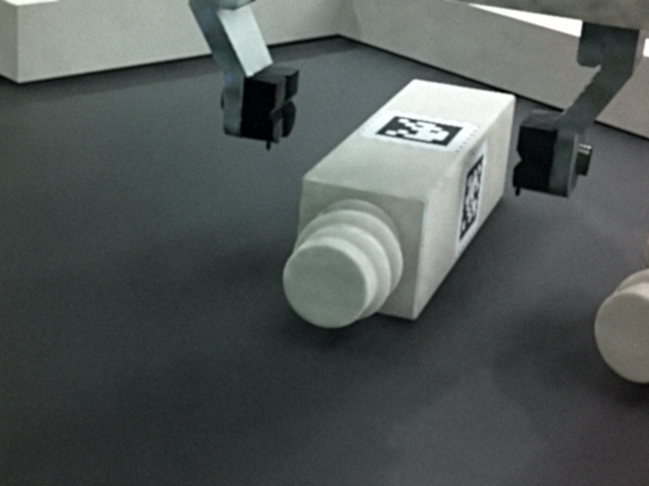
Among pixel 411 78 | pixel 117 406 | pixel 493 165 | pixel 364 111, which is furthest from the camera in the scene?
pixel 411 78

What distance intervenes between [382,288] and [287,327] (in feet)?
0.09

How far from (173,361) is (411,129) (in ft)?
0.34

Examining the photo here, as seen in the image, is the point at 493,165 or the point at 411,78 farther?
the point at 411,78

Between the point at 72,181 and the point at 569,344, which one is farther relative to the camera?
the point at 72,181

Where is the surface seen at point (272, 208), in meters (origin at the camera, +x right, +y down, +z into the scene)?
(-0.015, -0.010, 0.411)

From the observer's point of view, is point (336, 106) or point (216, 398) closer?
point (216, 398)

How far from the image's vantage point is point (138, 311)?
34.0cm

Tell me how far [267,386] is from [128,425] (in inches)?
1.36

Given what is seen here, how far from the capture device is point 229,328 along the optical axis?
33.5 centimetres

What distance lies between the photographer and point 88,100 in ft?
1.62

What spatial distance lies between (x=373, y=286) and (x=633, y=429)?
65mm

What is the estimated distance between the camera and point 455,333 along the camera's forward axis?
1.121ft

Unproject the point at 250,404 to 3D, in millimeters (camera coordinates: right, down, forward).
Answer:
(-15, 34, 302)

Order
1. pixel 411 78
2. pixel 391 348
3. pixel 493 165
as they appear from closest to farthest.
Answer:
pixel 391 348 → pixel 493 165 → pixel 411 78

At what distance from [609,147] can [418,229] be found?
6.79 inches

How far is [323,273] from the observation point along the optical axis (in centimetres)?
32.0

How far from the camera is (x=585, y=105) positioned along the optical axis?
1.135 feet

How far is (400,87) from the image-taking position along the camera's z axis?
1.769ft

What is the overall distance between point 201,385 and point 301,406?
0.02 m

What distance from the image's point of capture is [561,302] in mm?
364

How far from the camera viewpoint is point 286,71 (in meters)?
0.38

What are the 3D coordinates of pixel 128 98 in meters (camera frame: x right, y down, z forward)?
(-0.068, -0.050, 0.500)
